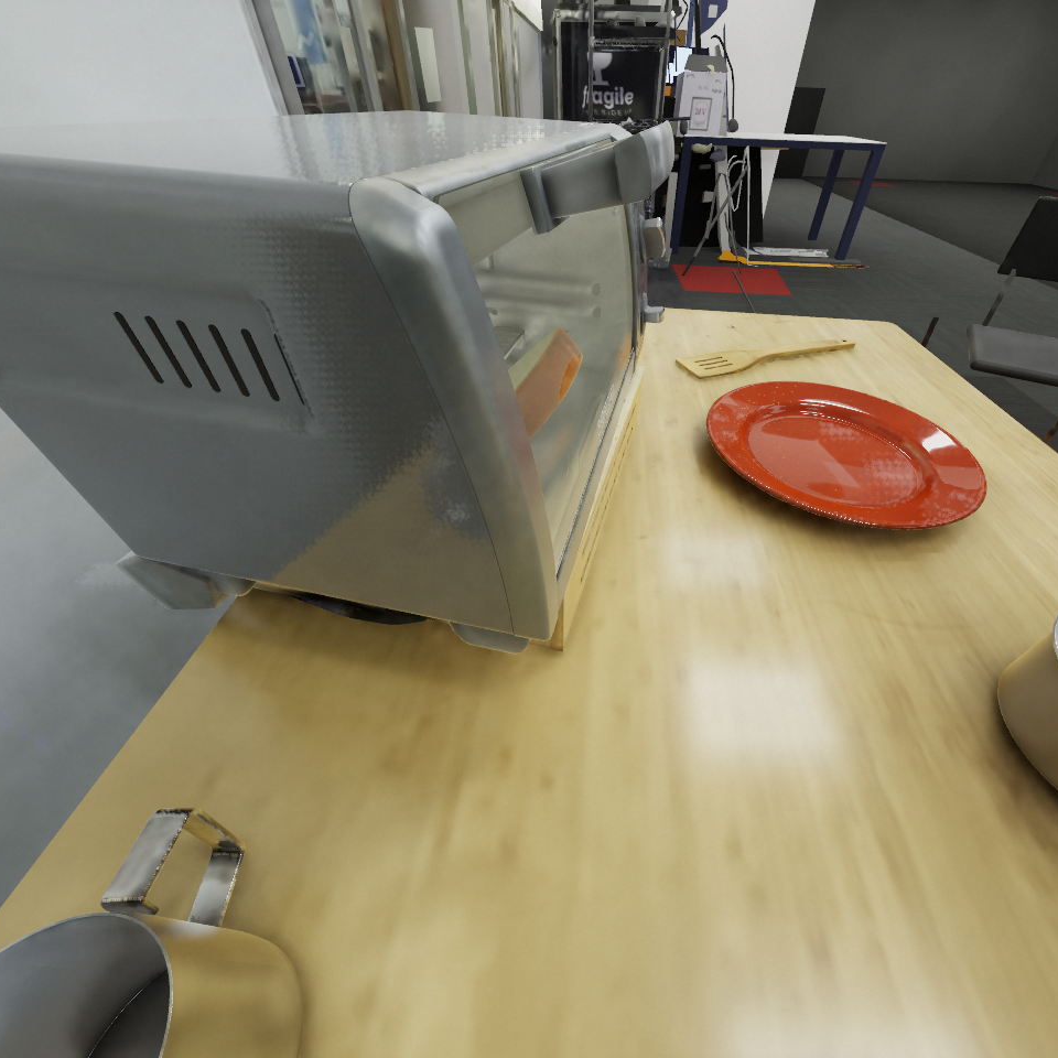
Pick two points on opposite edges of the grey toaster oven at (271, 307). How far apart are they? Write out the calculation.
Actual size ≈ 21.2 cm
Endpoints: (261, 581), (279, 115)
Size in the image = √((279 − 261)² + (581 − 115)²) = 466 px
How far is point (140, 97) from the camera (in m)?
0.439
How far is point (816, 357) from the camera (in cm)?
67.3
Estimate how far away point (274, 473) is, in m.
0.177
